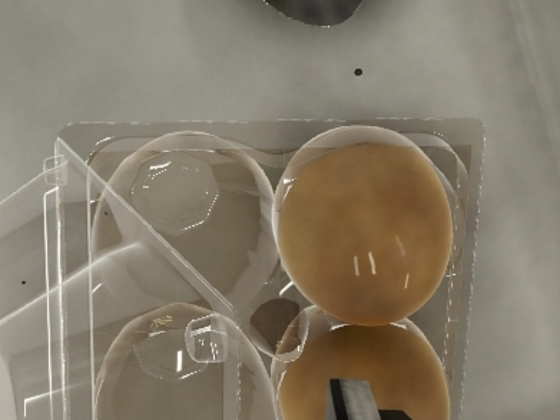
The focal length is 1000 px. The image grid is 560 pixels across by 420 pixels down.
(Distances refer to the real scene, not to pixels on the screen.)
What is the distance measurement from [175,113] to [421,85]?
0.237 ft

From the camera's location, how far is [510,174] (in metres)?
0.31

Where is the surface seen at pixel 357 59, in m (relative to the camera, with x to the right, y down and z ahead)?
(0.022, -0.043, 0.288)

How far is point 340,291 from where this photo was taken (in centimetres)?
23.7

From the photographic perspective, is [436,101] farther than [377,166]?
Yes

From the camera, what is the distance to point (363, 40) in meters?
0.29

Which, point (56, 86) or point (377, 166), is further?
point (56, 86)

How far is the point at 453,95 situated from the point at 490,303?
0.07 metres

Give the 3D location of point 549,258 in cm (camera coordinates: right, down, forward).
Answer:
(8.3, 1.5, 31.8)

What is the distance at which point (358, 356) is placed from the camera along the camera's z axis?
0.848 ft

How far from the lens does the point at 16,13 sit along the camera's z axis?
0.27 metres

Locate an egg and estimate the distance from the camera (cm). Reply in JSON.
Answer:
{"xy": [364, 198], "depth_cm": 23.8}

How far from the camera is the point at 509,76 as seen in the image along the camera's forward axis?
297 millimetres

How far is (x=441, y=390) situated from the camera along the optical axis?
0.26m

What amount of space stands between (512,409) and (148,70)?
0.530 feet

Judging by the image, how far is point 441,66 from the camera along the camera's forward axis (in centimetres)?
29.3
